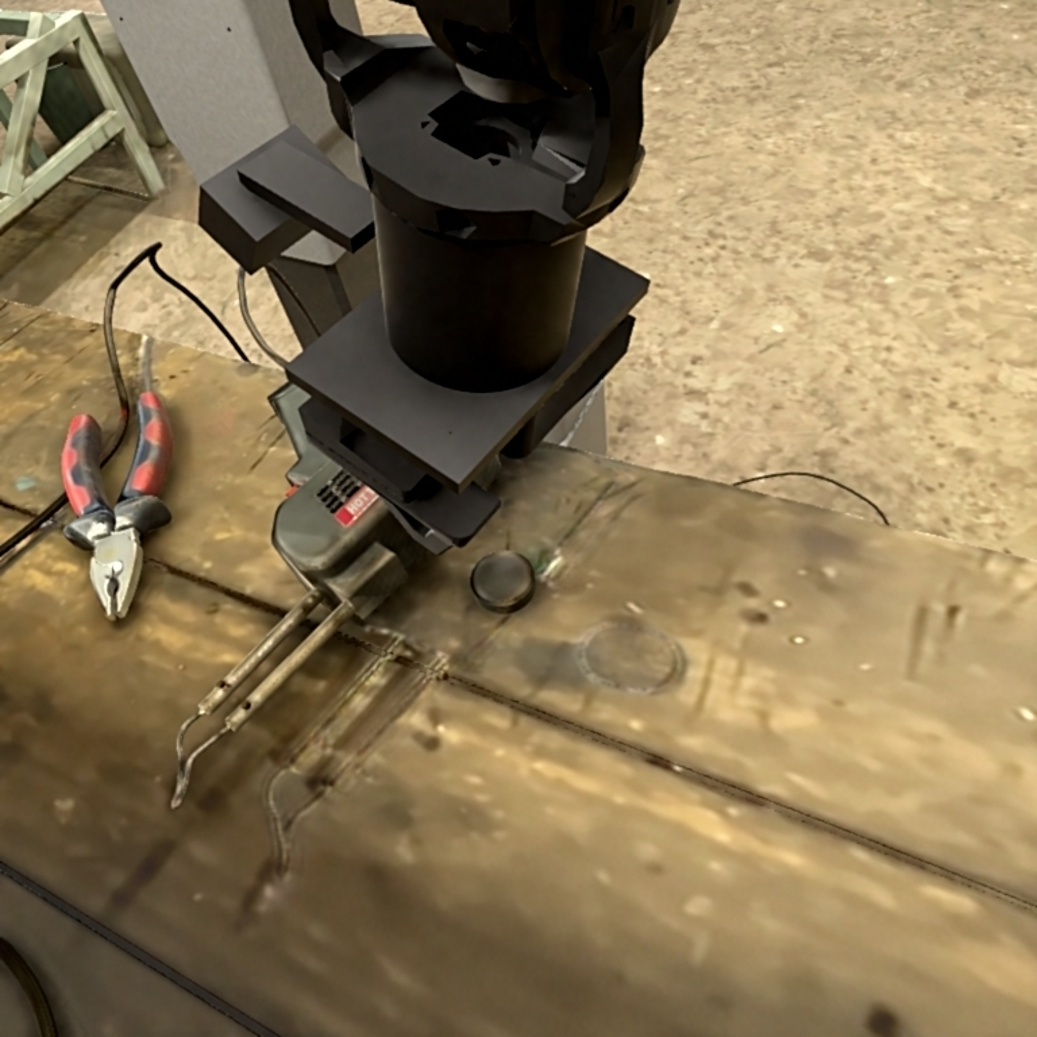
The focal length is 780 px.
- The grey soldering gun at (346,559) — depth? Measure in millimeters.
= 355
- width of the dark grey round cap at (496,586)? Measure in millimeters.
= 32
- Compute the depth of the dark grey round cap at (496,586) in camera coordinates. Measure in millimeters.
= 376
